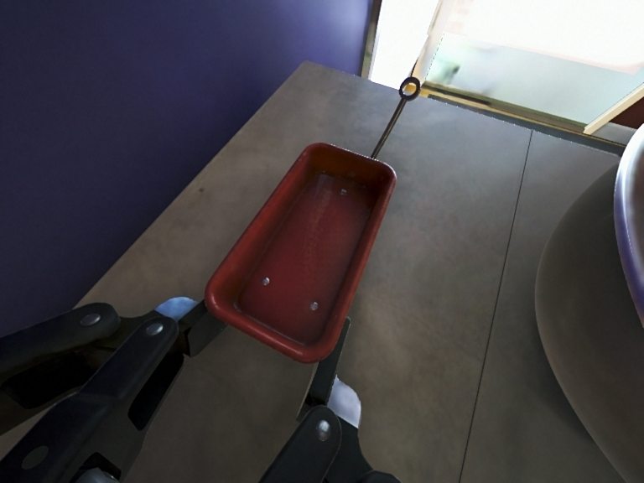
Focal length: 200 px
**How far away from the viewer does pixel (434, 114) sit in centimeters?**
18.0

**Give the depth of the red toy trailer at (288, 267) relative to the camera. Report lengths in centimeters.**
9.6

**Pixel (80, 11) — depth in centimeters?**
9.4

